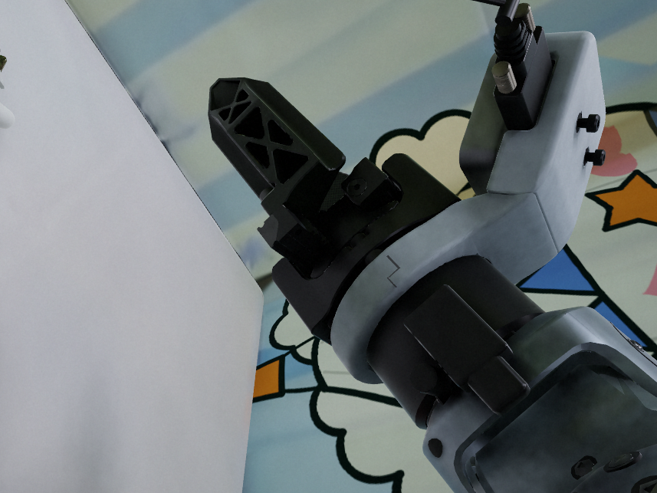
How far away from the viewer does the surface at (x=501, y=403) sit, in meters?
0.128
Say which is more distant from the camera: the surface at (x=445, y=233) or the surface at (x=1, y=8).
surface at (x=1, y=8)
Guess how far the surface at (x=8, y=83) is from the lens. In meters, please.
0.375
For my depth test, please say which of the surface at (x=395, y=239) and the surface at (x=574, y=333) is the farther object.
surface at (x=395, y=239)
